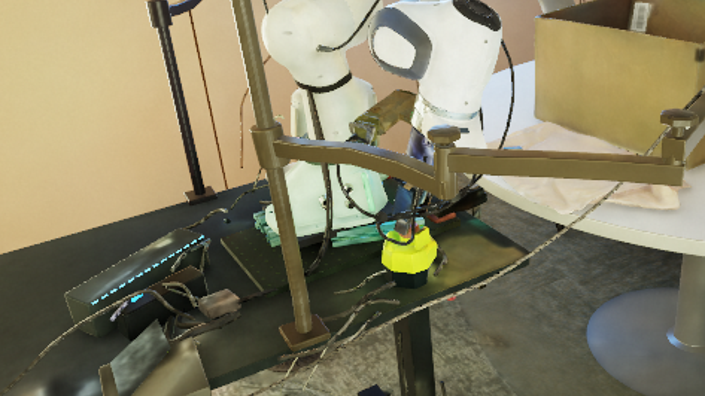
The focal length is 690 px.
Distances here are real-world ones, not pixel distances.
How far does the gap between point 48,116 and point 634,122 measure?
1950mm

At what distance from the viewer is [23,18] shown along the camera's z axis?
2.333 meters

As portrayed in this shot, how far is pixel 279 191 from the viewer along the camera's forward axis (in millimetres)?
899

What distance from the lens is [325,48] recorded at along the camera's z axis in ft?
3.444

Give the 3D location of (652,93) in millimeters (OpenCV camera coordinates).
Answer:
(621, -218, 1413)

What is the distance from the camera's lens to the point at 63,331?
108.5 centimetres

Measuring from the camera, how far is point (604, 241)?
2.538 metres

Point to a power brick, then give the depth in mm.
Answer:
(215, 301), 1078 mm

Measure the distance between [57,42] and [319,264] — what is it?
168.7 cm

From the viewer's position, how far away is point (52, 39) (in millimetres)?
2390

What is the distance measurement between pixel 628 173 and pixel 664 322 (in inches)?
65.24

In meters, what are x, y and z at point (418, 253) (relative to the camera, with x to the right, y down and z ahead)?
(0.101, 0.086, 1.058)

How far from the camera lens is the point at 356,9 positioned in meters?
1.112

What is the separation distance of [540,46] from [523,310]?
36.10 inches

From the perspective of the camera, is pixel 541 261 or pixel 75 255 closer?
pixel 75 255

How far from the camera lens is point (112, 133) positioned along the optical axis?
2578 millimetres

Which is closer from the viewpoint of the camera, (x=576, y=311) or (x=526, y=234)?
(x=576, y=311)

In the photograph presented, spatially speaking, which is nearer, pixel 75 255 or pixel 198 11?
pixel 75 255
